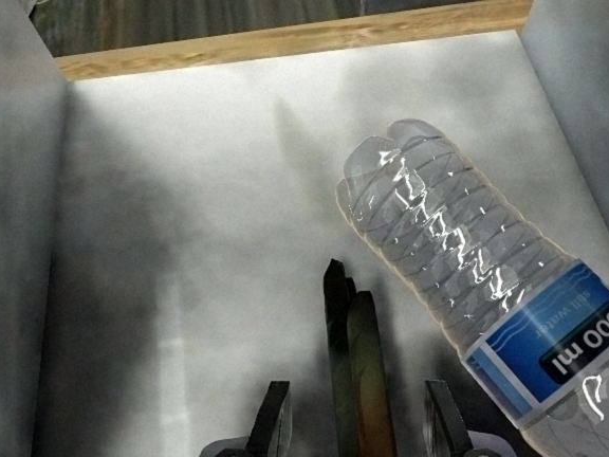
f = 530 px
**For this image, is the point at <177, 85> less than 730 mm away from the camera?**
yes

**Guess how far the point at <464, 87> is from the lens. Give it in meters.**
about 0.323 m

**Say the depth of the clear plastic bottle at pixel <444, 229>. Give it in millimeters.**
about 212 mm

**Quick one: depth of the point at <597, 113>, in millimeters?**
about 266 mm

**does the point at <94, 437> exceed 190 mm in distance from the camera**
yes

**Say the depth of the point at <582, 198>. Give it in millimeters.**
about 281 mm

